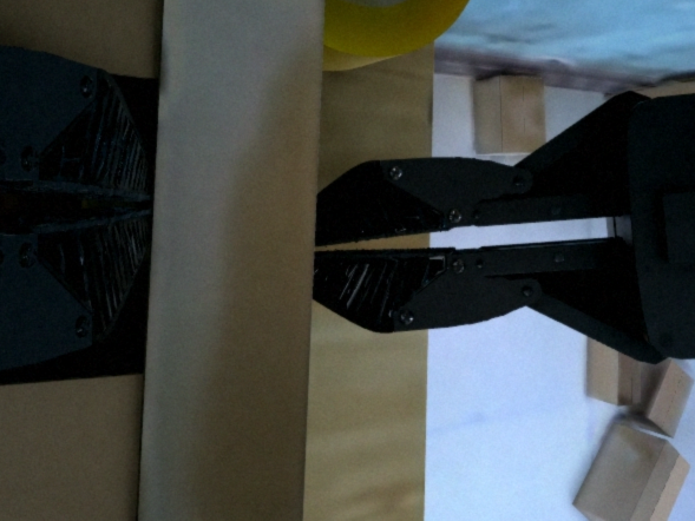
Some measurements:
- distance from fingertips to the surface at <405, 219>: 8.7 cm
